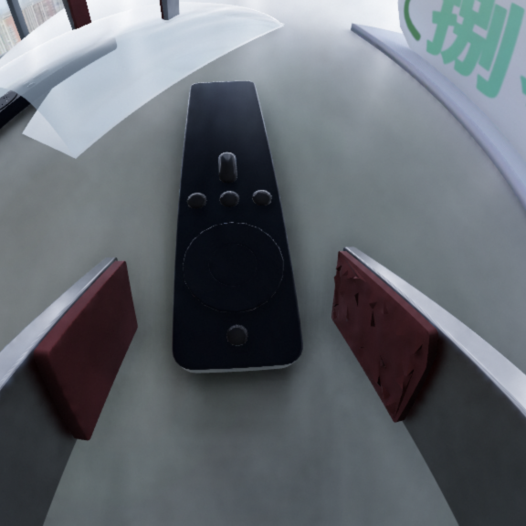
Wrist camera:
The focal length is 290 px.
Tell me which is closer to the gripper: the spot at pixel column 197, row 219 or the translucent plastic sheet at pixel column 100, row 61.
Answer:
the spot at pixel column 197, row 219
The spot at pixel column 485, row 99 sideways from the fingers: how far?
Answer:
212 mm to the right
